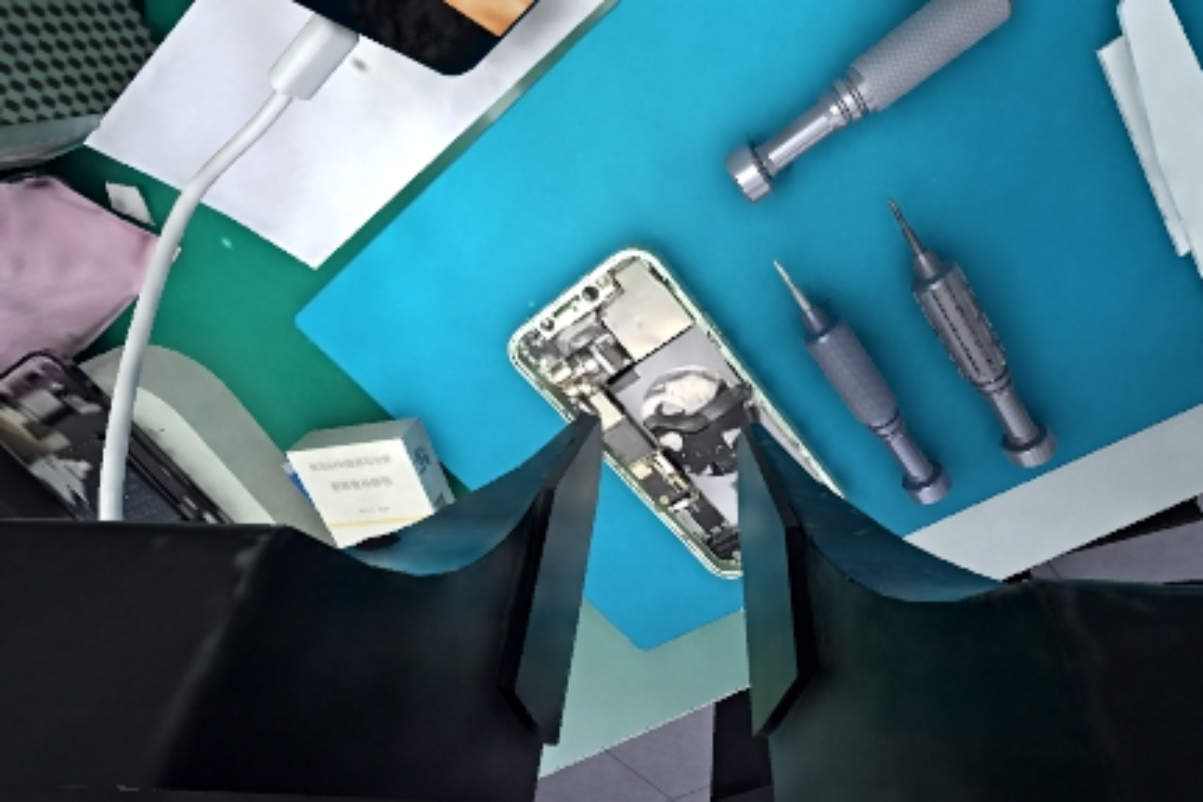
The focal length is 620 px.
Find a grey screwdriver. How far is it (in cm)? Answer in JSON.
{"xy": [976, 18], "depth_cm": 16.2}
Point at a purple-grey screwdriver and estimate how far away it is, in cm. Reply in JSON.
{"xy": [873, 399], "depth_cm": 21.9}
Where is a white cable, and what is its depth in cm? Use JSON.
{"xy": [137, 335], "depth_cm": 14.1}
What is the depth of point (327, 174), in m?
0.21
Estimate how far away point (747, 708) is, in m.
0.48
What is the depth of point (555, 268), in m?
0.22
